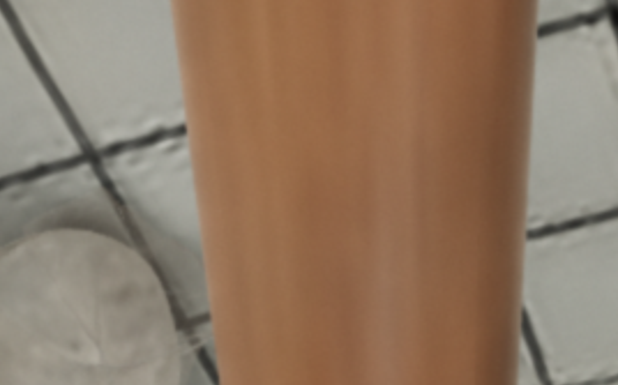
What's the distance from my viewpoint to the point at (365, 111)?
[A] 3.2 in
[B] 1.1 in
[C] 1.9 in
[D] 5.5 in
[A]
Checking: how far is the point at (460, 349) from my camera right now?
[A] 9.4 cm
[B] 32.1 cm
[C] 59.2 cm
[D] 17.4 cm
[A]
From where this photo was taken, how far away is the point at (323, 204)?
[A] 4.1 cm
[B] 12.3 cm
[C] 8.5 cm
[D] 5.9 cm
[C]
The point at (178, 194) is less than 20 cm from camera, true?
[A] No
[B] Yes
[A]
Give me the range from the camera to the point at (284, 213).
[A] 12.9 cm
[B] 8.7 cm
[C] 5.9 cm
[B]
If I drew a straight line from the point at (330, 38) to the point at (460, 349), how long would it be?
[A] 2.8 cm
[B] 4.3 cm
[A]
